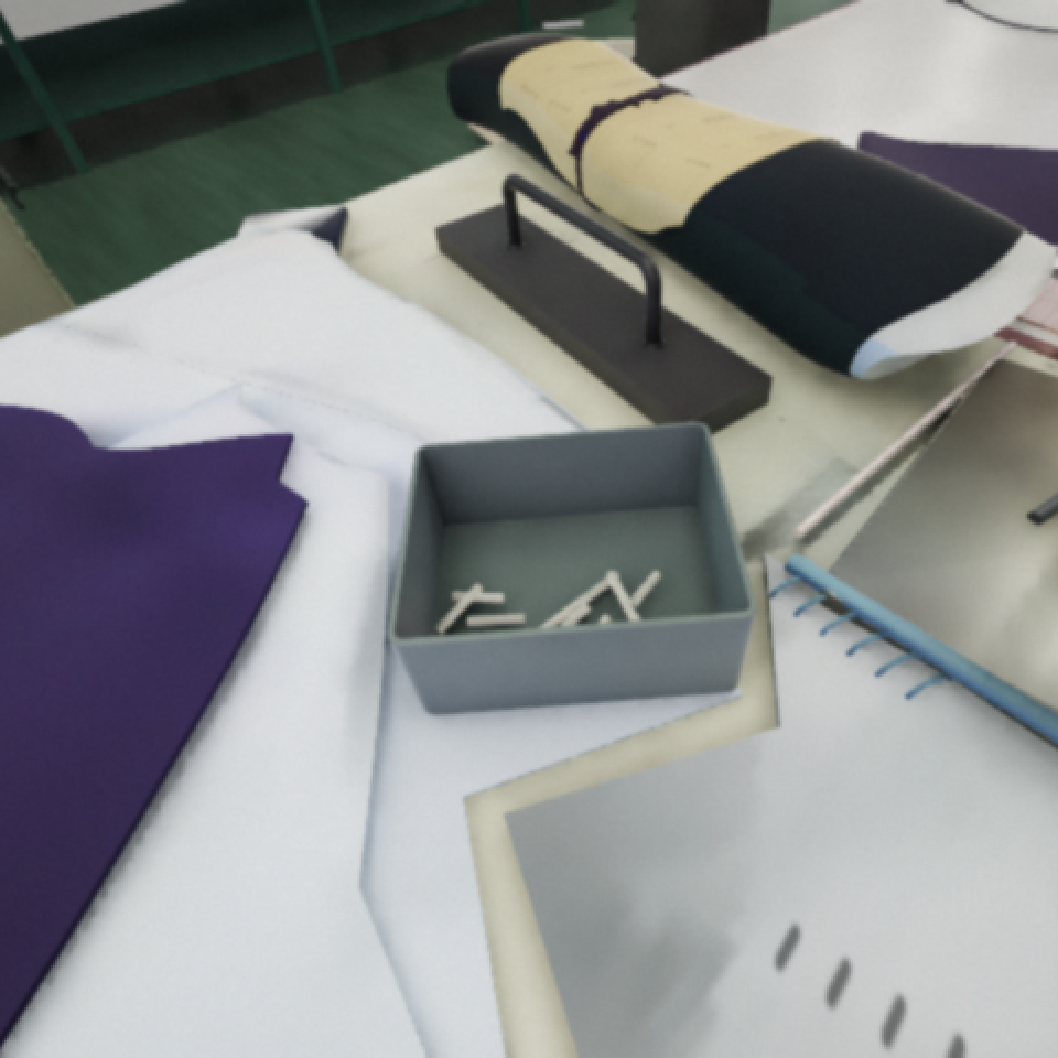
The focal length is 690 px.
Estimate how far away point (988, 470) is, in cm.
28.3
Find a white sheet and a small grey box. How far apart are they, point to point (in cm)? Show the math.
White sheet: pixel (298, 298), depth ≈ 41.2 cm
Small grey box: pixel (536, 534), depth ≈ 29.0 cm
Gap in the image plane ≈ 20.5 cm
Depth gap = 41.2 - 29.0 = 12.2 cm
Distance = √(gap in the image plane² + depth gap²) = √(20.5² + 12.2²) = 23.9 cm
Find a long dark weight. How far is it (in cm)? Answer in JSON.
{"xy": [688, 382], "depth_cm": 33.2}
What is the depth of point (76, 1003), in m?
0.18
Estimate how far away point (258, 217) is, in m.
0.50
